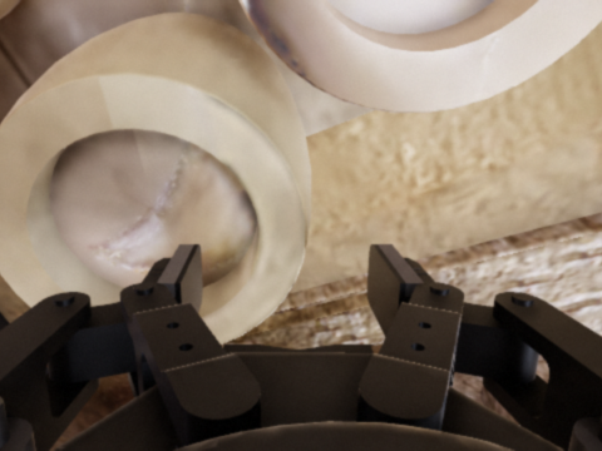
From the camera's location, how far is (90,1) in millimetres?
253

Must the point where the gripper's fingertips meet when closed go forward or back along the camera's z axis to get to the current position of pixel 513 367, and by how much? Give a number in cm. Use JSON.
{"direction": "back", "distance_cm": 4.7}

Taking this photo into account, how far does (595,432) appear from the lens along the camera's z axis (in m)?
0.086

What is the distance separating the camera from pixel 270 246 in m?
0.183

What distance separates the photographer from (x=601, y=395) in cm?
8.9

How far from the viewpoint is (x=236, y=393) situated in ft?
0.223

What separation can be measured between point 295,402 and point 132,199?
0.136 meters

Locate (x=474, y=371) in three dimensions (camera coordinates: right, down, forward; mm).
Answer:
(43, 36, 121)

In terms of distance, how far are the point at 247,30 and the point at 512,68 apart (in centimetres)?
16.2

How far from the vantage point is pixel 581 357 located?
0.313ft

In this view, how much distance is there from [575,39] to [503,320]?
0.093m

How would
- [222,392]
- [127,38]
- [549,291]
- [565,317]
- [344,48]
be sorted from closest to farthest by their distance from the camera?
[222,392] → [565,317] → [344,48] → [127,38] → [549,291]

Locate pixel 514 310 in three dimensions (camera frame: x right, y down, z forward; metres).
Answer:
(0.050, 0.020, 0.115)

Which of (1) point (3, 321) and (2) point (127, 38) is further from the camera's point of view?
(1) point (3, 321)

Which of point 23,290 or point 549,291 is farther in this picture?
point 549,291

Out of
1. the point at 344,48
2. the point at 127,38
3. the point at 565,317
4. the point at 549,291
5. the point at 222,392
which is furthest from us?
the point at 549,291

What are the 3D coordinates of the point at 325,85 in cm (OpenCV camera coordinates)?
(0.8, -4.5, 15.3)

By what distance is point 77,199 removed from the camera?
188 millimetres

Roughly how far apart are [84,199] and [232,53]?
0.086 meters

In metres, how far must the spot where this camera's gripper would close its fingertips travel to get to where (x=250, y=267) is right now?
0.033

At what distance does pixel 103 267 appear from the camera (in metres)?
0.206

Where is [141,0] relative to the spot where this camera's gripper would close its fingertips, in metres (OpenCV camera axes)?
(-0.083, -0.141, 0.090)

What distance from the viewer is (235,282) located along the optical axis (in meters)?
0.202

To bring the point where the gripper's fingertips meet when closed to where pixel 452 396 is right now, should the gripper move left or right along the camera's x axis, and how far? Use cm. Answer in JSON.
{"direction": "right", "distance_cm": 3.2}

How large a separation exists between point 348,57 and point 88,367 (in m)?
0.116

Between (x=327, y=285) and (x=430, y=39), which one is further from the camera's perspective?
(x=327, y=285)
